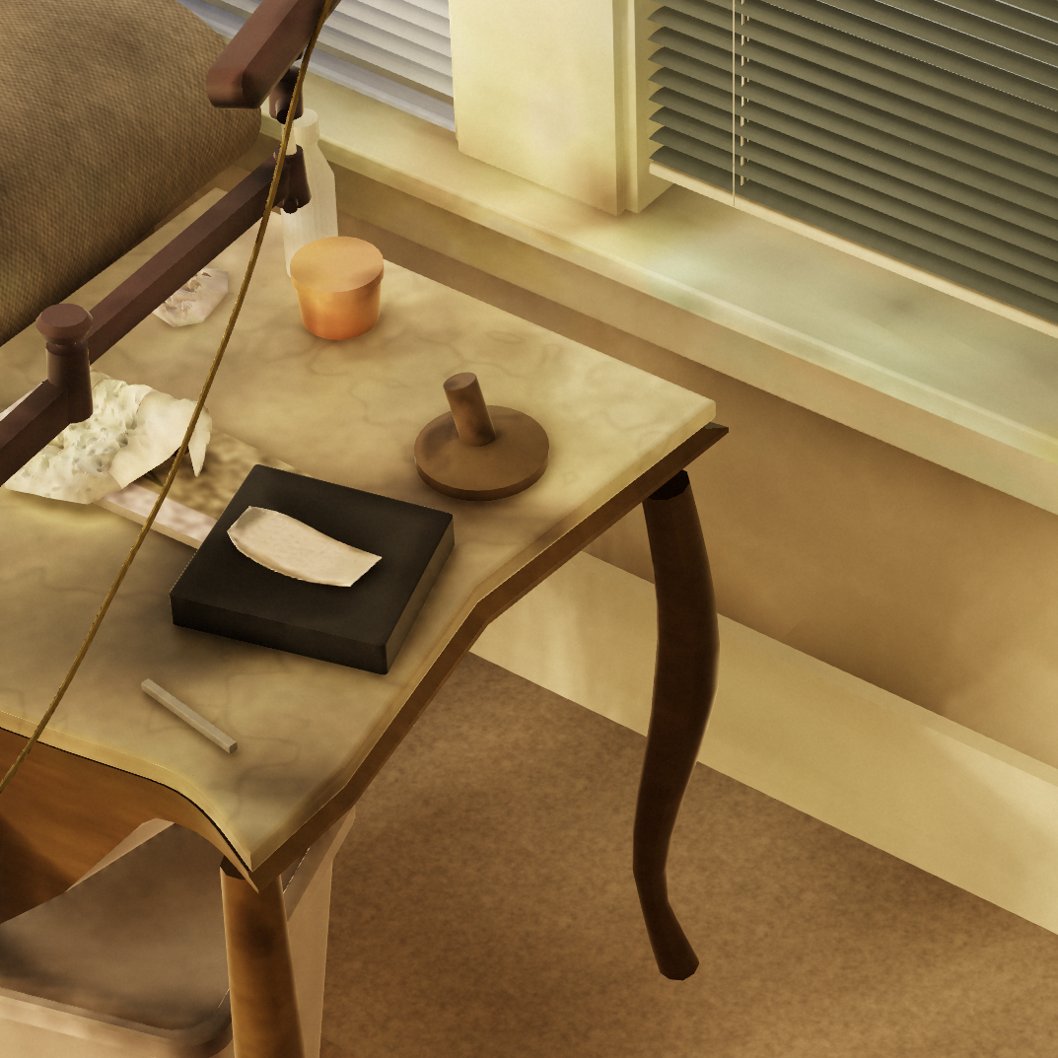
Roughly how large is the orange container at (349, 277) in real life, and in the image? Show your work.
Real size ≈ 8.2 cm
Edges: (337, 236), (337, 339)
Size in pixels = 339 - 236 = 103 px
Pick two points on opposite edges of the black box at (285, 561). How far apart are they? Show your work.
Real size ≈ 16.6 cm
Edges: (204, 541), (426, 597)
Size in pixels = √((426 - 204)² + (597 - 541)²) = 229 px
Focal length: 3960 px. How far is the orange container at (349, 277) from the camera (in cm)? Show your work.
Depth = focal length · real size / size in pixels = 3960 · 8.2 / 103 = 315.3 cm
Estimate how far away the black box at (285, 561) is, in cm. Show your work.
Depth = focal length · real size / size in pixels = 3960 · 16.6 / 229 = 287.1 cm
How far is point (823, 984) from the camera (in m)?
3.314
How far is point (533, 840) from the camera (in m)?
3.452
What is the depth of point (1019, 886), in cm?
335.2
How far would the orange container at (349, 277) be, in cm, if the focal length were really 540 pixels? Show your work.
Depth = focal length · real size / size in pixels = 540 · 8.2 / 103 = 43.0 cm
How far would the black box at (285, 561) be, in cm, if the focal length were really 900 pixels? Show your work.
Depth = focal length · real size / size in pixels = 900 · 16.6 / 229 = 65.2 cm
